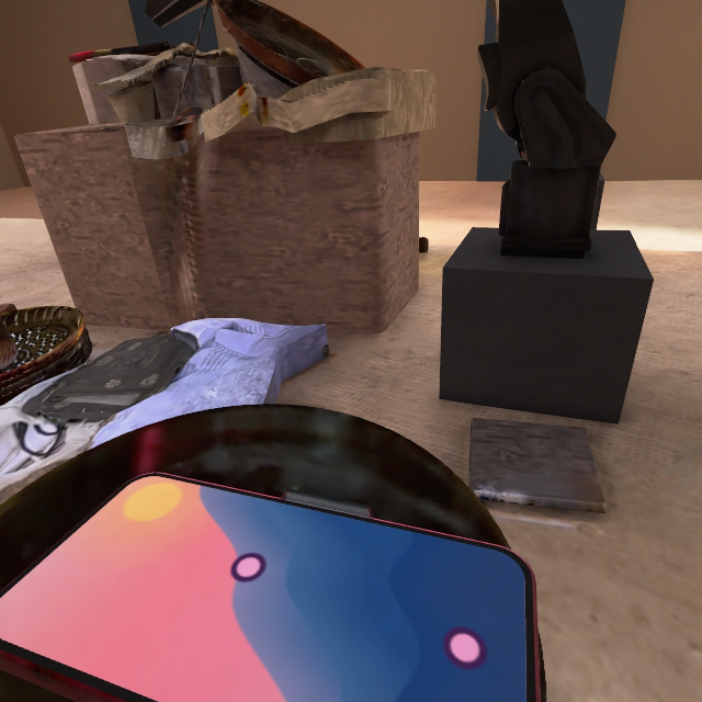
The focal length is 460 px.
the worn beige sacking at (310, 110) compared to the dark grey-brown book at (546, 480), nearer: dark grey-brown book
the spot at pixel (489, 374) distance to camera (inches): 15.0
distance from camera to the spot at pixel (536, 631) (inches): 4.9
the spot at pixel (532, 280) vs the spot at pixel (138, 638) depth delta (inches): 8.2
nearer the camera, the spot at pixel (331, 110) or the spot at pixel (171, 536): spot at pixel (171, 536)
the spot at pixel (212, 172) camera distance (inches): 20.5
